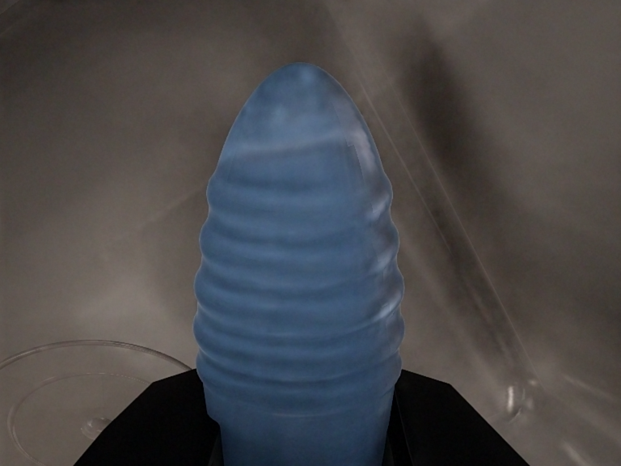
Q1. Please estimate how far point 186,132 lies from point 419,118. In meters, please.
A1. Approximately 0.039 m

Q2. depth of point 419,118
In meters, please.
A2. Approximately 0.083 m

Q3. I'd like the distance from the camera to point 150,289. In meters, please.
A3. Approximately 0.104 m

